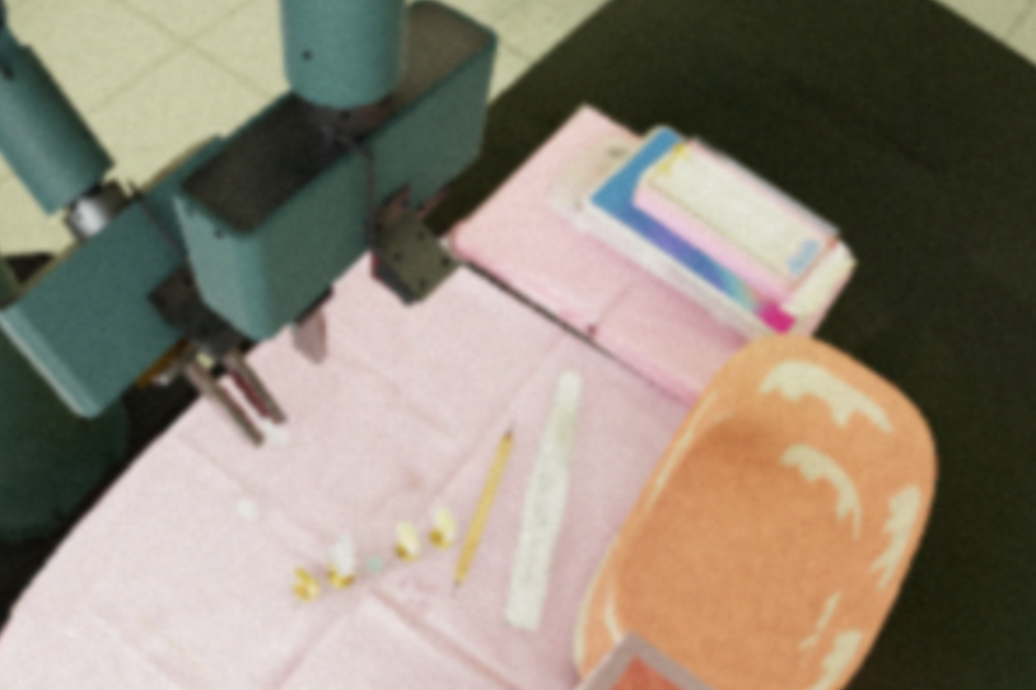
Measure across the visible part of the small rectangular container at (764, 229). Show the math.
Actual size ≈ 11.7 cm
Opposite edges: (675, 163), (822, 261)
Apparent size = √((822 - 675)² + (261 - 163)²) = 177 px
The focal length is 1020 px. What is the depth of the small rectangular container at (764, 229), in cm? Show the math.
Depth = focal length · actual size / apparent size = 1020 · 11.7 / 177 = 67.4 cm
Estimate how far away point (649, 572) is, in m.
0.606
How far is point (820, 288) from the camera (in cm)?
61.9
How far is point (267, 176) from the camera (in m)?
0.370
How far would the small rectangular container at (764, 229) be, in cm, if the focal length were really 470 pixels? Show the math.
Depth = focal length · actual size / apparent size = 470 · 11.7 / 177 = 31.1 cm
